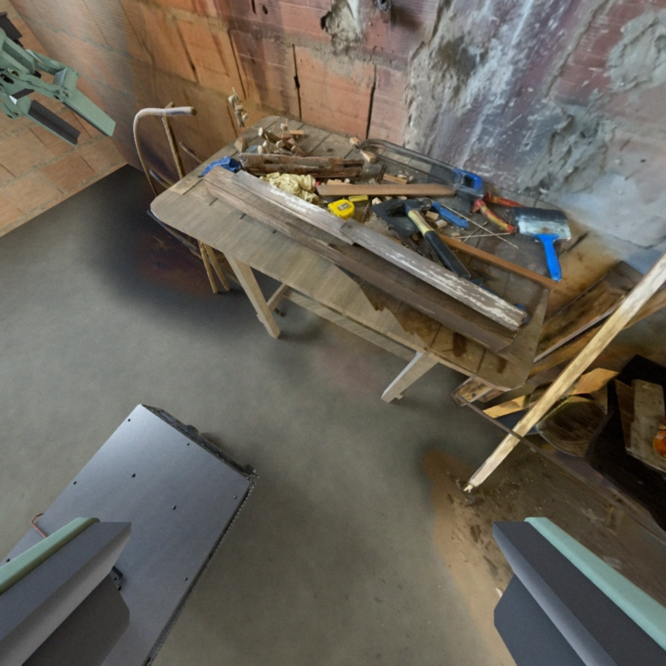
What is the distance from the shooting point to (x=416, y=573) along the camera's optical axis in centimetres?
99.0

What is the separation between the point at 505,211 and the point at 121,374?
187.8cm

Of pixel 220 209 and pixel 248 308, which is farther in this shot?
pixel 248 308

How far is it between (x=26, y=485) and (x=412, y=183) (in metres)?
2.067

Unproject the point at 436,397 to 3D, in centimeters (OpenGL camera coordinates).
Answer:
(55.2, -34.6, -129.2)

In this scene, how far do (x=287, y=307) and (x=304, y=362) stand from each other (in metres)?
0.385

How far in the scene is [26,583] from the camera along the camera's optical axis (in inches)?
1.51

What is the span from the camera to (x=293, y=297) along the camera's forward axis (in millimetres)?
1337

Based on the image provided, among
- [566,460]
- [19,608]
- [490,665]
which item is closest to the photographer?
[19,608]

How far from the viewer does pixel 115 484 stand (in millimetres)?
810

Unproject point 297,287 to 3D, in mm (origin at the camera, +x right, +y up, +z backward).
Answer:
(-83, 107, -563)

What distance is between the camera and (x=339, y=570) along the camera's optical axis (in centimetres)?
99.5

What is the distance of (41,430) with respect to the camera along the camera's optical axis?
1229 mm

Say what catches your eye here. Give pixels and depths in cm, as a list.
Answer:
- rough brown log [306,164]: 69.2 cm
- weathered board [270,216]: 60.0 cm
- light tan wooden strip [596,340]: 69.4 cm
- weathered wooden strip [384,248]: 50.9 cm
- hammer [441,248]: 52.7 cm

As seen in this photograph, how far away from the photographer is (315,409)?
126.8 centimetres

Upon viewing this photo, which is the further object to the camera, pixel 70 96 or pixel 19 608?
pixel 70 96

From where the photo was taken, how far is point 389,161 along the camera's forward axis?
2.504 ft

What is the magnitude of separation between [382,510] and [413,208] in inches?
47.43
